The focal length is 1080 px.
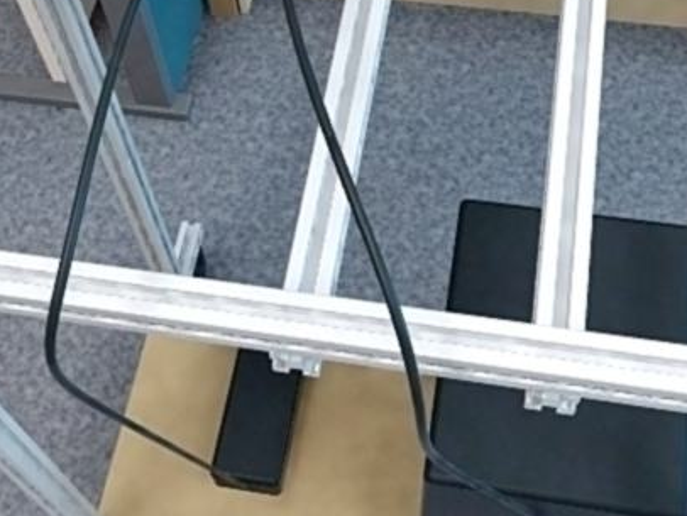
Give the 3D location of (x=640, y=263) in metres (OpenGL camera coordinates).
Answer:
(0.199, -0.003, -0.733)

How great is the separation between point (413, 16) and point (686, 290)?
657mm

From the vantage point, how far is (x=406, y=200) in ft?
3.829

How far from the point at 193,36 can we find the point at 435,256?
400mm

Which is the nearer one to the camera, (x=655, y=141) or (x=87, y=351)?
(x=87, y=351)

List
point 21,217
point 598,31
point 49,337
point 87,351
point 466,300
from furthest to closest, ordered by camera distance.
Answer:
point 21,217, point 87,351, point 466,300, point 598,31, point 49,337

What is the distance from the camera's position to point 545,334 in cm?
42.0

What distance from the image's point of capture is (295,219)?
1162 mm

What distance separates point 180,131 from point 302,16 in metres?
0.212

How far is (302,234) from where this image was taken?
0.467m

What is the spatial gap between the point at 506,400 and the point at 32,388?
0.572 metres

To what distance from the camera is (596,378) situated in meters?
0.411

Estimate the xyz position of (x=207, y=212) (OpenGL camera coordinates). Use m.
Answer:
(-0.148, 0.050, -1.170)

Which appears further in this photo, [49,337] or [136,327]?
[136,327]

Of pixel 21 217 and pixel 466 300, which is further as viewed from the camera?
pixel 21 217

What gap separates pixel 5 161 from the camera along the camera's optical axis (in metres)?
1.211

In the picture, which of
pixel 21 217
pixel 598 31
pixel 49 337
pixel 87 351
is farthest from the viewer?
pixel 21 217

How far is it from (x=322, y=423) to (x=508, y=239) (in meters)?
0.301

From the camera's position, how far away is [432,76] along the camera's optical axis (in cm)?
124.1

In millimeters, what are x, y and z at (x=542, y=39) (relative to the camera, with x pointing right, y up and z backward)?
(231, 254, -1260)

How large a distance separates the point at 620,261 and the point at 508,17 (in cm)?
61.4

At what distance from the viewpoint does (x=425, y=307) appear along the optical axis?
1.108 metres

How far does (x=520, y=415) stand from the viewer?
0.687m
